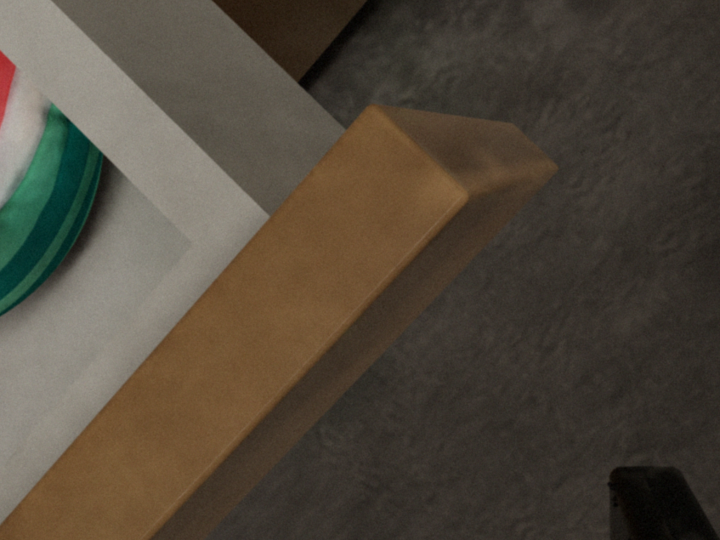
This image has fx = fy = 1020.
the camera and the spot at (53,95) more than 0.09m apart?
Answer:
yep
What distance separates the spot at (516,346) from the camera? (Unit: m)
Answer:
0.98
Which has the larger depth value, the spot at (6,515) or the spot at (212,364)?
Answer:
spot at (6,515)
